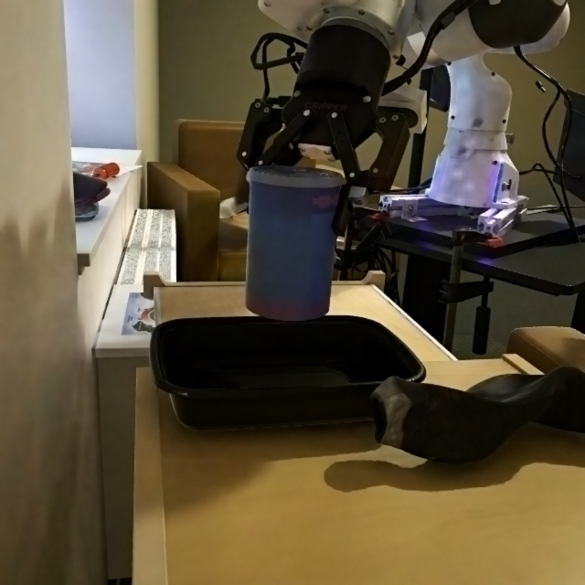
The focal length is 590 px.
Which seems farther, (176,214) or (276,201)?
(176,214)

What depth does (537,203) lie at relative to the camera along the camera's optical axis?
1.66 meters

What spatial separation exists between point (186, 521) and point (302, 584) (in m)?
0.08

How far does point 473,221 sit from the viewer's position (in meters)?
1.23

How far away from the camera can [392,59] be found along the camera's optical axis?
0.53 m

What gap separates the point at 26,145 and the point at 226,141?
6.125 feet

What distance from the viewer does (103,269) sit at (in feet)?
3.40

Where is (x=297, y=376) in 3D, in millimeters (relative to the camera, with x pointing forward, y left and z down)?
(549, -5, 77)

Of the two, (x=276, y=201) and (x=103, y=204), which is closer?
(x=276, y=201)

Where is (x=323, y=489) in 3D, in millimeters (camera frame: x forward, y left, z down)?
(398, -21, 132)

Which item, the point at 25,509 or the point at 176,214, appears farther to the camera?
the point at 176,214

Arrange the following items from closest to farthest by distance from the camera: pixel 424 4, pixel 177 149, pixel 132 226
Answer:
pixel 424 4, pixel 132 226, pixel 177 149

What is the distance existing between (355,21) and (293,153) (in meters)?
0.12

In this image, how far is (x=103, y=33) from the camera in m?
1.83

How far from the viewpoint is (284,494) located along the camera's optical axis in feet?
1.28

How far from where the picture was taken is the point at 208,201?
5.877 feet

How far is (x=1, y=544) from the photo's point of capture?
16.57 inches

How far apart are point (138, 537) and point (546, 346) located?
598 mm

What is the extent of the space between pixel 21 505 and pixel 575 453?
0.44m

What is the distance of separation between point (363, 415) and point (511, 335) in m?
0.42

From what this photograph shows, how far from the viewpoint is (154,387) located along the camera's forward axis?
1.666 ft

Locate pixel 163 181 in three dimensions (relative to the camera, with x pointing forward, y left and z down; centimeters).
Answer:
(207.9, 45.2, -38.8)

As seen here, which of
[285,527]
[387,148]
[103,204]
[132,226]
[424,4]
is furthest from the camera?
[132,226]
